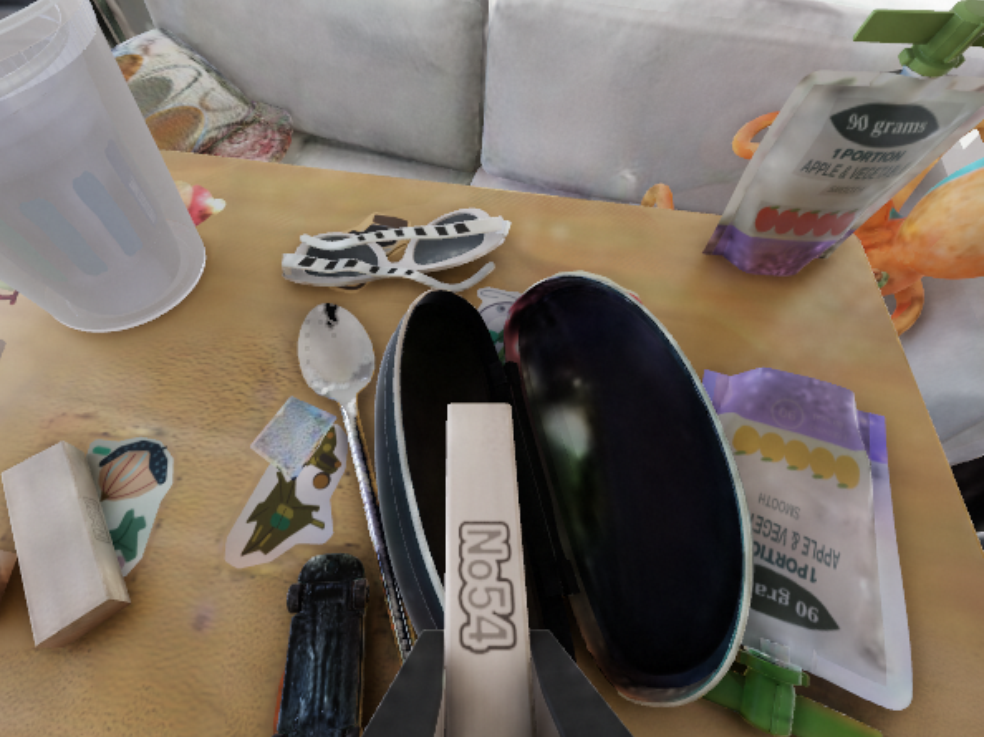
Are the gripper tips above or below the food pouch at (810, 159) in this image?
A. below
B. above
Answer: A. below
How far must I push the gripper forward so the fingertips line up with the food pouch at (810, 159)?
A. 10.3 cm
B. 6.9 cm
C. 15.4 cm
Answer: C. 15.4 cm
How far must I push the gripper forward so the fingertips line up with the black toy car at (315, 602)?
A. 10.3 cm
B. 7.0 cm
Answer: B. 7.0 cm
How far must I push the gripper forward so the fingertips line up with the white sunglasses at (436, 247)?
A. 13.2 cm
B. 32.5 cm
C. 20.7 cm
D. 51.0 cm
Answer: C. 20.7 cm
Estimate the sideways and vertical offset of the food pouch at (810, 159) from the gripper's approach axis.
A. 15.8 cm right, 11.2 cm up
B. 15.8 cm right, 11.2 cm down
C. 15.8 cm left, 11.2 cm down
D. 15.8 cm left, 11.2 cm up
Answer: A. 15.8 cm right, 11.2 cm up
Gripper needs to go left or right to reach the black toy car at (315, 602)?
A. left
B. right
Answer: A. left
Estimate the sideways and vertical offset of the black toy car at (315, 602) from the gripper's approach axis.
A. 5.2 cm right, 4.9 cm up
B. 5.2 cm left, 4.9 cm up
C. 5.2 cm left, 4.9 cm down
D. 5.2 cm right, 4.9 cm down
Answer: C. 5.2 cm left, 4.9 cm down
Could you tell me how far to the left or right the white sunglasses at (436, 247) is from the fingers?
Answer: 1.4 cm left
